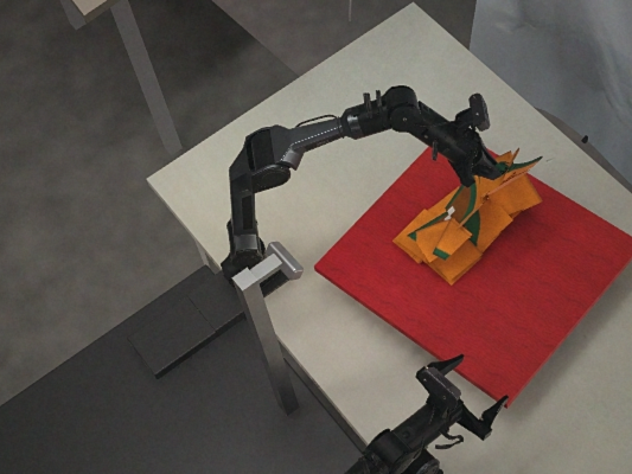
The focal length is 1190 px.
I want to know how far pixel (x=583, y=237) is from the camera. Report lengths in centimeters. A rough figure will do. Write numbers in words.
two hundred thirty-five centimetres

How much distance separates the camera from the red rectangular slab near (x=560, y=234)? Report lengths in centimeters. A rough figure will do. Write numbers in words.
two hundred thirty-six centimetres

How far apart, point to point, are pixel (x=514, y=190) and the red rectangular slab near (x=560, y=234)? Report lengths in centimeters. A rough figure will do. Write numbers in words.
fourteen centimetres

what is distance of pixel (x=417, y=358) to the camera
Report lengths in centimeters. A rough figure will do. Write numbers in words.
two hundred thirty-four centimetres

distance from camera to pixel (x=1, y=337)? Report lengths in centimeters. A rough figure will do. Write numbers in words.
three hundred thirty-three centimetres

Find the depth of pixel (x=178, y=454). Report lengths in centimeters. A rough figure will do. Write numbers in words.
two hundred thirty-two centimetres

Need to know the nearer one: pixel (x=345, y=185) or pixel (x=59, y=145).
pixel (x=345, y=185)

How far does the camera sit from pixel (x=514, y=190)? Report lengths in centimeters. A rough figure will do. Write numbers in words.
two hundred thirty-one centimetres

